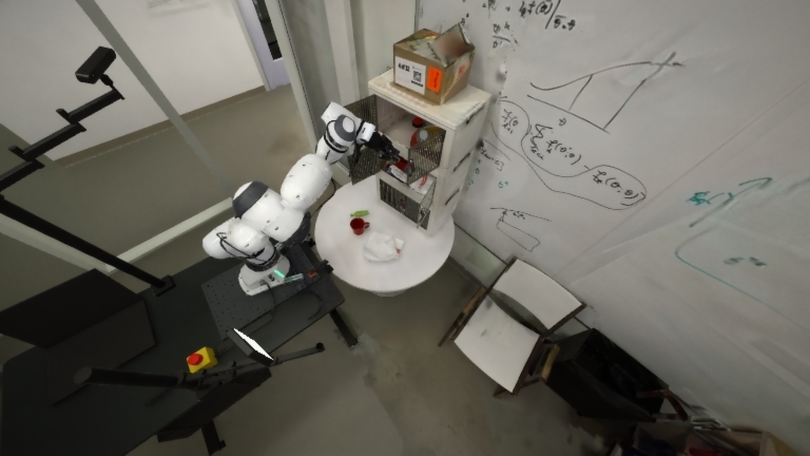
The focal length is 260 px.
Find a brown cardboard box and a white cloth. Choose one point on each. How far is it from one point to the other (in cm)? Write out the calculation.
Brown cardboard box: pixel (421, 57), depth ≈ 97.6 cm
White cloth: pixel (391, 248), depth ≈ 159.3 cm
Gap in the image plane ≈ 78.1 cm
Depth gap = 159.3 - 97.6 = 61.7 cm
Straight-line distance = √(gap in the image plane² + depth gap²) = √(78.1² + 61.7²) = 99.5 cm
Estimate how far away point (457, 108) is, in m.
1.063
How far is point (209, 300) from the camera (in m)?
1.178
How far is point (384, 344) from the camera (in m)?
1.996
